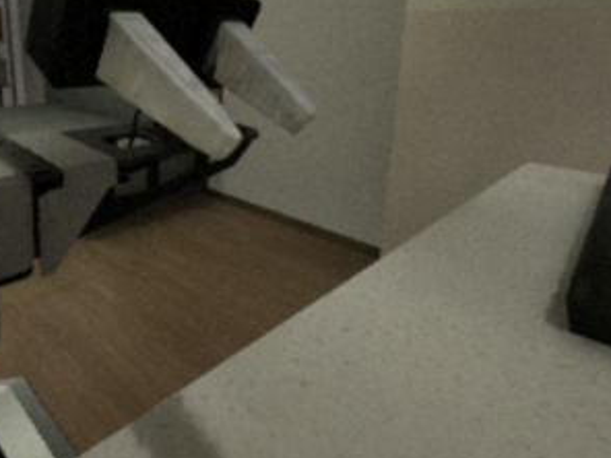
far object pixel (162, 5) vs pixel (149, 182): pixel (149, 182)
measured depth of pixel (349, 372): 9 in
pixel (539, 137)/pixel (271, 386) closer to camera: pixel (271, 386)
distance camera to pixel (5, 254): 13 in
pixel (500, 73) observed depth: 58 in
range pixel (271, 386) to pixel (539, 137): 58 in
